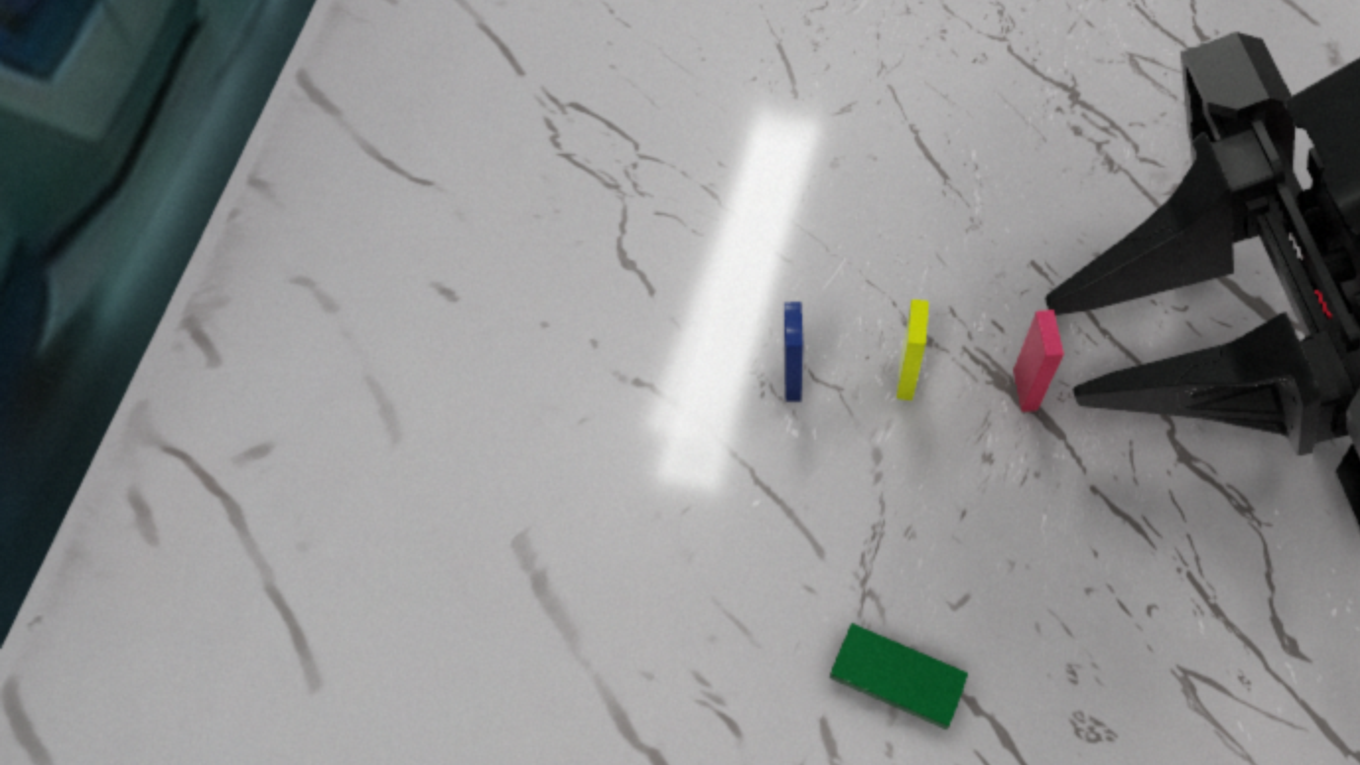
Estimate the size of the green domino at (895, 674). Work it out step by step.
Physical span: about 4.3 cm
Endpoints: (840, 651), (958, 701)
Span in pixels = sqrt((958 - 840)^2 + (701 - 651)^2) = 128 px
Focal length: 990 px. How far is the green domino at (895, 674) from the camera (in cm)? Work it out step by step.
Depth = focal length * physical span / span in pixels = 990 * 4.3 / 128 = 33.3 cm
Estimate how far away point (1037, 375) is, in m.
0.372
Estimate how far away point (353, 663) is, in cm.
35.5
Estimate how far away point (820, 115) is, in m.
0.479
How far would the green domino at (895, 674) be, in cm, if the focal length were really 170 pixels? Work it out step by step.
Depth = focal length * physical span / span in pixels = 170 * 4.3 / 128 = 5.7 cm
